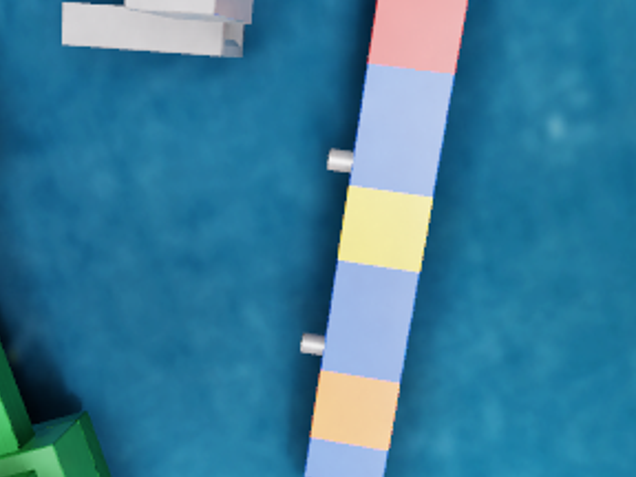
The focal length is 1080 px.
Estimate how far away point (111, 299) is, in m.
0.30
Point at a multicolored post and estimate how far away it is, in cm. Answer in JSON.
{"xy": [387, 279], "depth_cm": 26.1}
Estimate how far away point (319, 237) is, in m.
0.28
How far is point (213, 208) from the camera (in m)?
0.28
